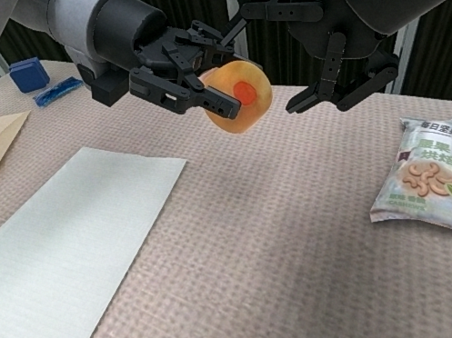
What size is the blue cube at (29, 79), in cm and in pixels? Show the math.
Real size ≈ 8.0 cm
Endpoints: (24, 60), (33, 90)
Apparent size = √((33 - 24)² + (90 - 60)²) = 31 px
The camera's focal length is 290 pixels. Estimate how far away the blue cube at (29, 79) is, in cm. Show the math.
Depth = focal length × real size / apparent size = 290 × 8.0 / 31 = 74.8 cm
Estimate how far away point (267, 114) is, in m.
0.535
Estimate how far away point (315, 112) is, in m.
0.520
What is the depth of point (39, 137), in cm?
58.9
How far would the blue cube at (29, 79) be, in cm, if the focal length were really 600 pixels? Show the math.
Depth = focal length × real size / apparent size = 600 × 8.0 / 31 = 154.8 cm
